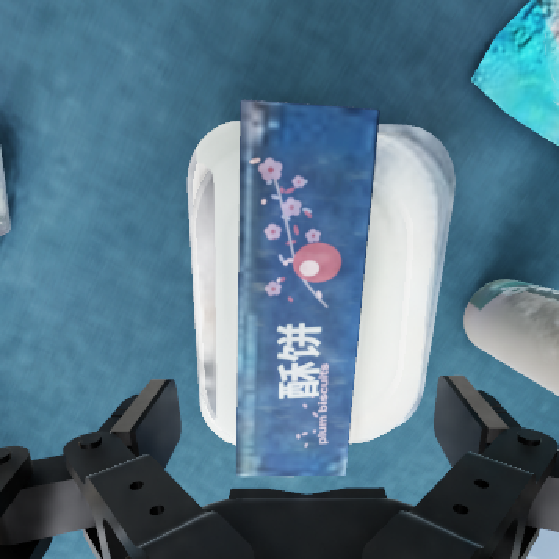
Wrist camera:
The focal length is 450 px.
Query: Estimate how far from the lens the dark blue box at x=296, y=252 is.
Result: ~0.210 metres.
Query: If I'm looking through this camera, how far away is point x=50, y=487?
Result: ~0.094 metres.
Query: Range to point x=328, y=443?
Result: ~0.221 metres.
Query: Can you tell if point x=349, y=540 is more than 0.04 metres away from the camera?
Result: Yes.
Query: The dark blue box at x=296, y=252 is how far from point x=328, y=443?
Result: ~0.098 metres.
